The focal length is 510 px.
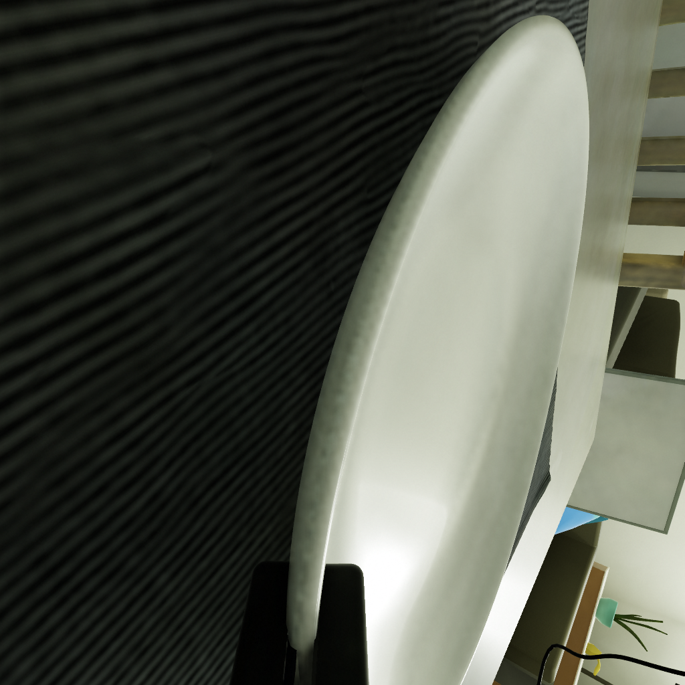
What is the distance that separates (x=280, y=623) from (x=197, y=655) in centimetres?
5.0

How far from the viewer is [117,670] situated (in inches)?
3.47

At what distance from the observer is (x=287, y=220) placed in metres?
0.098

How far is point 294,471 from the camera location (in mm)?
118

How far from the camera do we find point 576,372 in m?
0.402

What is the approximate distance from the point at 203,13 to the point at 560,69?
0.297ft

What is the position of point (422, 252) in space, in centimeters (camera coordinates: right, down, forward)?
(1.7, -2.0, 11.0)

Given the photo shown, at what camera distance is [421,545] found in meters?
0.160

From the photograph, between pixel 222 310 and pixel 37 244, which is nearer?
pixel 37 244

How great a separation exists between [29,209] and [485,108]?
0.272 feet

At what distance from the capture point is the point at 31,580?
7.2 cm

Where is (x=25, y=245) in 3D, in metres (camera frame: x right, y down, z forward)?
(-0.039, -0.012, 0.062)

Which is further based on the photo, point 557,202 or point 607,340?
point 607,340

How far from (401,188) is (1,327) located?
53 mm

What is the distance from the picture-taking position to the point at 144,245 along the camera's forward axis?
0.245ft

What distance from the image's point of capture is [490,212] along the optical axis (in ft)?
0.483

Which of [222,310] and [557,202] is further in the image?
[557,202]

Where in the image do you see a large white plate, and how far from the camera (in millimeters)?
[457,298], 141 millimeters
